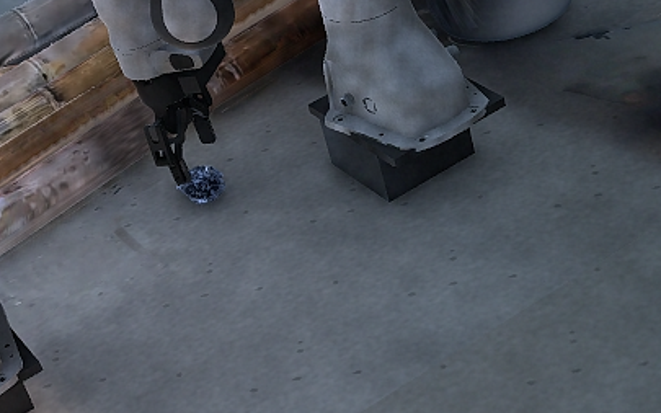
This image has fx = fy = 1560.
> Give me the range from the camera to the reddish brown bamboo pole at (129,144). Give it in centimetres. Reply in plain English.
I'd say 220 cm.
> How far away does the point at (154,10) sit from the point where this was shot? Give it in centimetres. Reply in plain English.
Somewhere near 186 cm.
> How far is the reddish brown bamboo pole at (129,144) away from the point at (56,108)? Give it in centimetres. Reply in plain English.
It's about 21 cm.
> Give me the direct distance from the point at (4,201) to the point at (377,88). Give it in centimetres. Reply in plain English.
About 55 cm.
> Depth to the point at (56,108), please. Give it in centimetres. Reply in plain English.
It's 236 cm away.
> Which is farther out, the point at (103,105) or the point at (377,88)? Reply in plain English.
The point at (103,105) lies farther out.
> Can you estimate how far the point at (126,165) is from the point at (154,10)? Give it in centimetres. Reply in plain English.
Close to 40 cm.
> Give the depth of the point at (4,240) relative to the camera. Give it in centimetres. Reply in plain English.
It's about 210 cm away.
